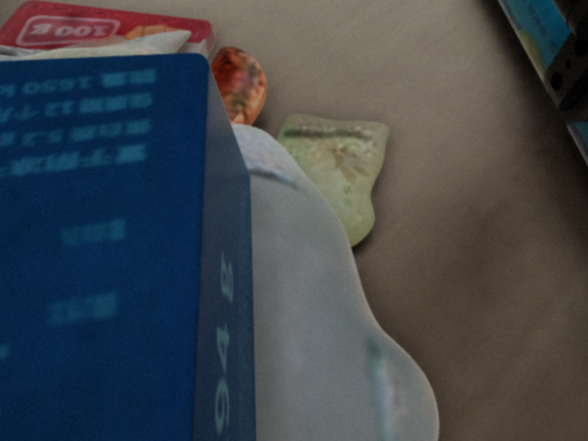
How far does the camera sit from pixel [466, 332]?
approx. 14.6 cm
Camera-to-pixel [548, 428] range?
approx. 13.2 cm
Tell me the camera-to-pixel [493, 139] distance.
approx. 17.4 cm
